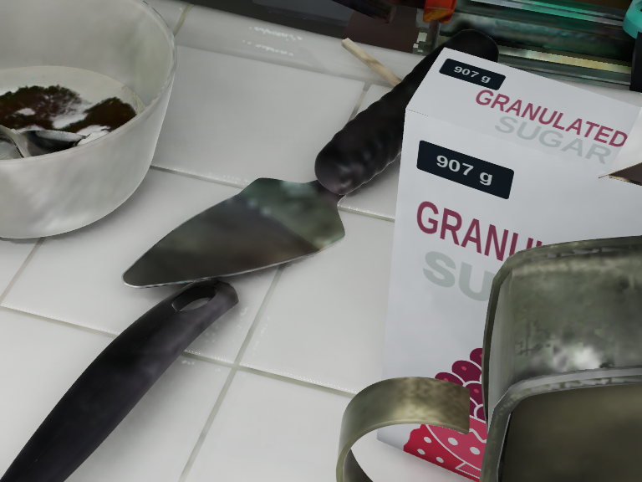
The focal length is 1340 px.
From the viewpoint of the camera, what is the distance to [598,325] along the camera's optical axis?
336mm

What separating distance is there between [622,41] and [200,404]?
0.500 metres

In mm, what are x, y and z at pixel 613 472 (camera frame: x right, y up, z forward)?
(77, -61, 350)

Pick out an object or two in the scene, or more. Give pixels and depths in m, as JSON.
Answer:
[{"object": "cake server", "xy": [180, 257], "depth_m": 0.591}, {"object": "wooden chopstick", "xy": [369, 61], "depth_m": 0.722}, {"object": "black serving spoon", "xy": [67, 426], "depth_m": 0.499}]

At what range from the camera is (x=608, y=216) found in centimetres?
41.4

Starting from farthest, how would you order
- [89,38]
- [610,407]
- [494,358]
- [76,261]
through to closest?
[89,38] > [76,261] > [494,358] > [610,407]

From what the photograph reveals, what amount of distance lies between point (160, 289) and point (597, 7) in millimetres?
479

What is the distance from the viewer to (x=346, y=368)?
567 mm

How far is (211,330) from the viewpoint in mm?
581

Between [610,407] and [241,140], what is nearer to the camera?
[610,407]

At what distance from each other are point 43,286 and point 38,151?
0.261 feet

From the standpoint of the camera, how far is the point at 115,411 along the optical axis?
50.6 cm

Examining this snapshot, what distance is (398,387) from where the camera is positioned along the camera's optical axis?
0.375 m

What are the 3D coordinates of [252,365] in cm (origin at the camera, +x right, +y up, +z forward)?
(-2.9, -5.3, 56.7)

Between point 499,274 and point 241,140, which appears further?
point 241,140

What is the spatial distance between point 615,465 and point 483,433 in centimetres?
15.5

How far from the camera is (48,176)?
0.569 metres

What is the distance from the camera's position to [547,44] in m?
0.941
